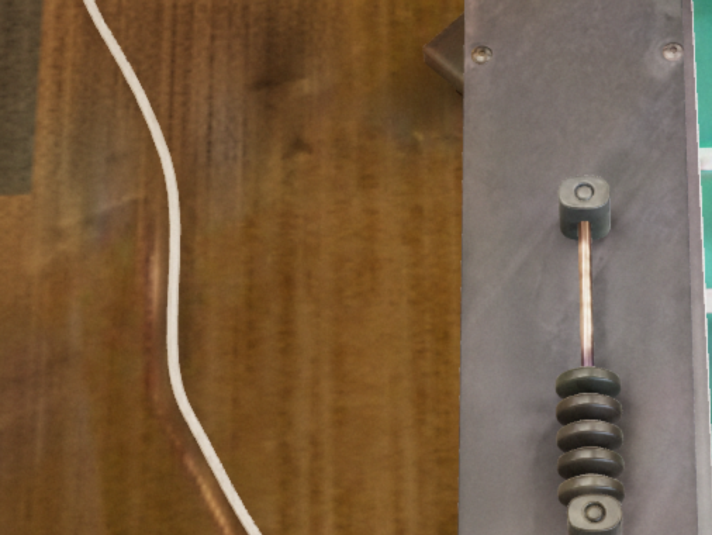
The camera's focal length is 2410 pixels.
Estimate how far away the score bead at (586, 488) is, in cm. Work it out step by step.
Real size ≈ 3.0 cm
Endpoints: (557, 491), (623, 486)
Apparent size = √((623 − 557)² + (491 − 486)²) = 66 px
Depth = focal length × real size / apparent size = 2410 × 3.0 / 66 = 109.5 cm
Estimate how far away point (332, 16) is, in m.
2.253
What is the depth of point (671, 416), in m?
1.138
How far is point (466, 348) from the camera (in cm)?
115.5
